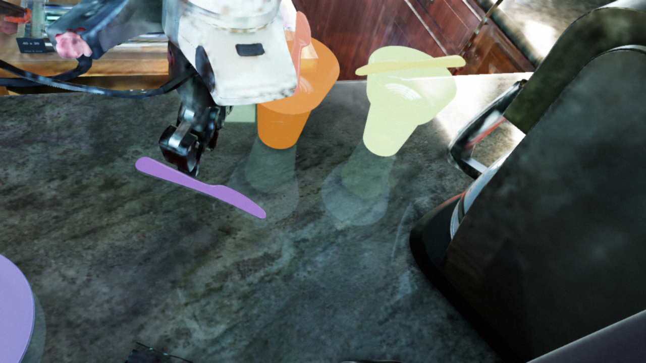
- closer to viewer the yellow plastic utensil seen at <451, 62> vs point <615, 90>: point <615, 90>
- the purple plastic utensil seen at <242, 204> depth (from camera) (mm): 546
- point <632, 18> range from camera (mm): 301
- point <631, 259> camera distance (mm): 342
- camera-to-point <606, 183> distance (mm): 335
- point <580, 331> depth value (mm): 404
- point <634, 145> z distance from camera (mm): 310
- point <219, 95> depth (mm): 311
